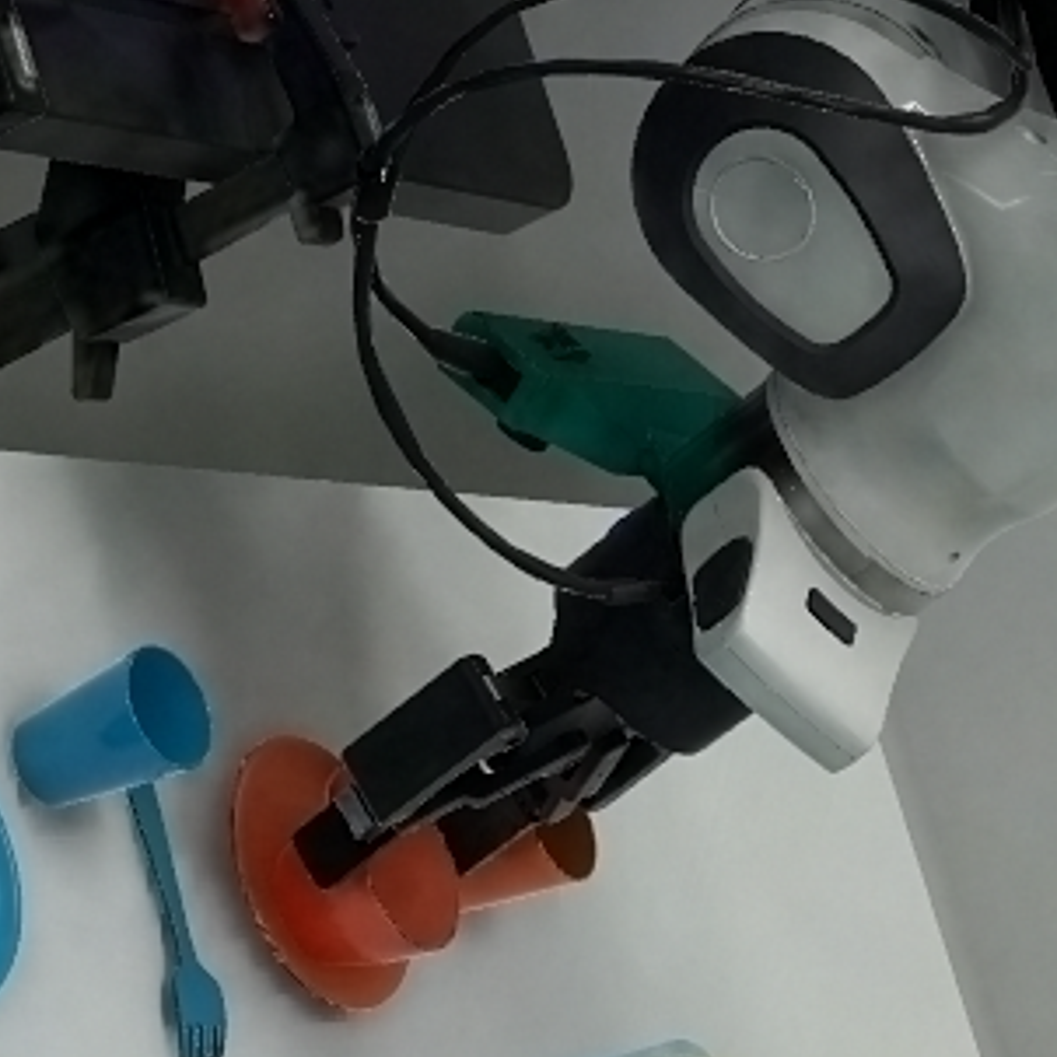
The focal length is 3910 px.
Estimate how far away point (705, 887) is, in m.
1.57
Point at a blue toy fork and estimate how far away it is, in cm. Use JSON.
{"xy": [194, 985], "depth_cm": 124.9}
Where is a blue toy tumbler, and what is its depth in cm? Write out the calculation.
Pixel: (57, 747)
Endpoints: (22, 780), (202, 690)
Apparent size = sqrt((202 - 22)^2 + (780 - 690)^2) = 201 px
Actual size: about 6.3 cm
Depth = focal length * actual size / apparent size = 3910 * 6.3 / 201 = 122.6 cm
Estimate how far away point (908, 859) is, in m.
1.73
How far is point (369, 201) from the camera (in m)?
1.10
